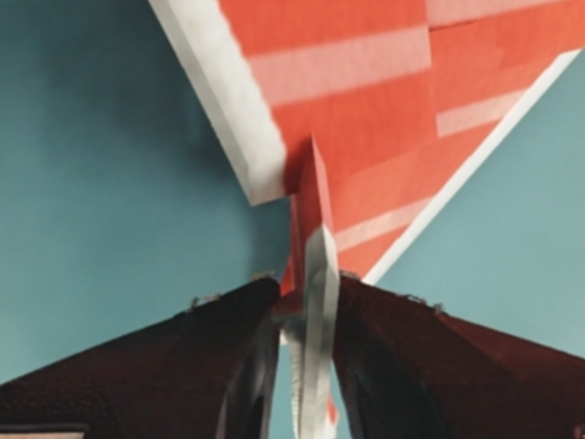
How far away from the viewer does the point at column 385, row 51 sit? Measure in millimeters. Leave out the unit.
135
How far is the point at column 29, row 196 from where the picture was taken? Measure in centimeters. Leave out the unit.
15.4
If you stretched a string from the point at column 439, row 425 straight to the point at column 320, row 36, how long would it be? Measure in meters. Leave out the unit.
0.062
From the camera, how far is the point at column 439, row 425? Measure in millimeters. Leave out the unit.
87
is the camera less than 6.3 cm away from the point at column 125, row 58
No.
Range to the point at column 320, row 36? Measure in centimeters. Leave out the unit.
12.5
